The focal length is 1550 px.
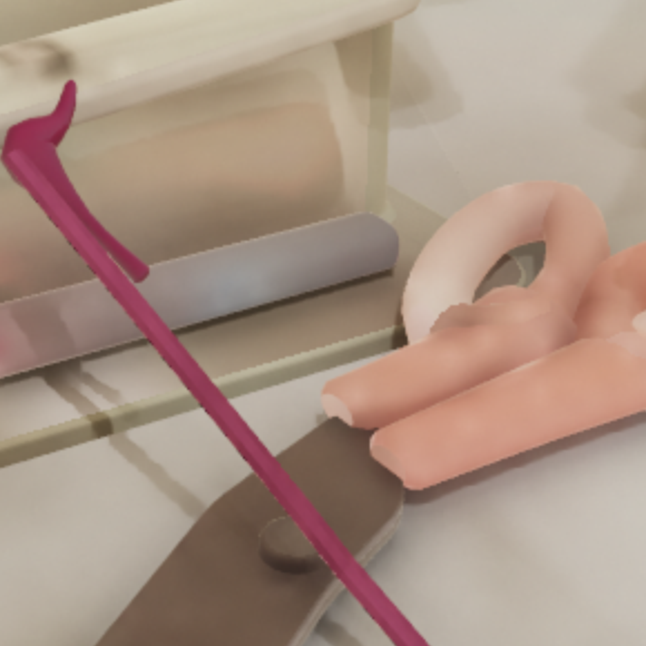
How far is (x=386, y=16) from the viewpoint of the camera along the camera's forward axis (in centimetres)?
23.8

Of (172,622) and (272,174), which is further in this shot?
(272,174)

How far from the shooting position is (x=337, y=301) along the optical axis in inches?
11.28

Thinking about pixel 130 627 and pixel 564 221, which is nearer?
pixel 130 627

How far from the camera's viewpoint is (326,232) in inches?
11.30

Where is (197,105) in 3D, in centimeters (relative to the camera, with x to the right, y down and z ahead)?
(-2.3, -3.9, 27.7)

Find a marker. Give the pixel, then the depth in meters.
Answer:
(288, 261), 0.279 meters

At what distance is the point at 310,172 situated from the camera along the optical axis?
29.9 cm

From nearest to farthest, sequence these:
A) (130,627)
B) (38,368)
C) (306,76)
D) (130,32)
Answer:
1. (130,627)
2. (130,32)
3. (38,368)
4. (306,76)

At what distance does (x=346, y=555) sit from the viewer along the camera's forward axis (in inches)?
7.43

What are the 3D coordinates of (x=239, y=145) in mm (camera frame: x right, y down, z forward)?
(-15, -33, 287)

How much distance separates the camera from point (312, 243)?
0.283 m

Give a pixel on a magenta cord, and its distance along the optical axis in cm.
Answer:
[248, 446], 19.4 cm

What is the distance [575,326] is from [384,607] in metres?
0.090

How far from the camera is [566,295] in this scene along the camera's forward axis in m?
0.267

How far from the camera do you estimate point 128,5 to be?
26.0 cm

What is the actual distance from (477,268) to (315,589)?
0.301 ft

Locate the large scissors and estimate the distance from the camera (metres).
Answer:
(379, 415), 0.238 metres

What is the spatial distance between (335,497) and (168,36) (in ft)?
0.234
